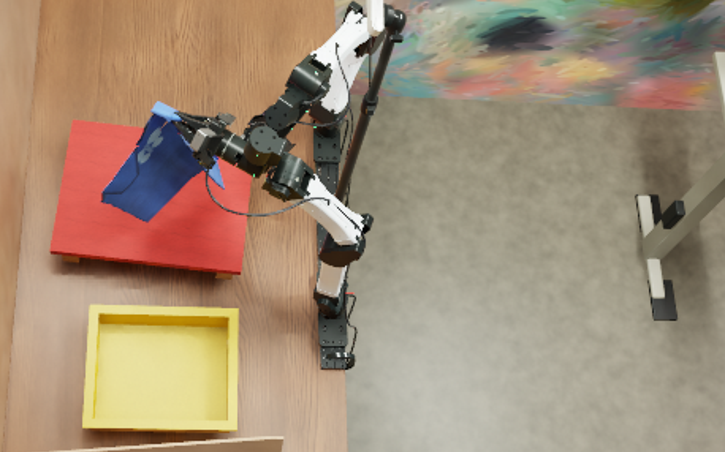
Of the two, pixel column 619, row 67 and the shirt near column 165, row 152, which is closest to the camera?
the shirt near column 165, row 152
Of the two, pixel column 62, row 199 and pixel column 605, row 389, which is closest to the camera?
pixel column 62, row 199
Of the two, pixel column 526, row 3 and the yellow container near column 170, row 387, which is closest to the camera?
the yellow container near column 170, row 387
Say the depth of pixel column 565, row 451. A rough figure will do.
3.6 meters
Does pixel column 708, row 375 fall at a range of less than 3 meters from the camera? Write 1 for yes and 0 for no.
0
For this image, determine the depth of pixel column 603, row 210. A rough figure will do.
3.9 meters
